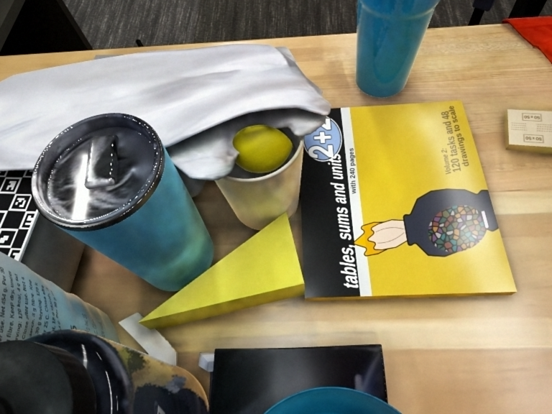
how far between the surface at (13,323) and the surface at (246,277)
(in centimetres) 17.7
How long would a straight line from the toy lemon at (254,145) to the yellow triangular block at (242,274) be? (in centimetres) 12.1
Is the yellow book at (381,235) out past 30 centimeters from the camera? Yes.
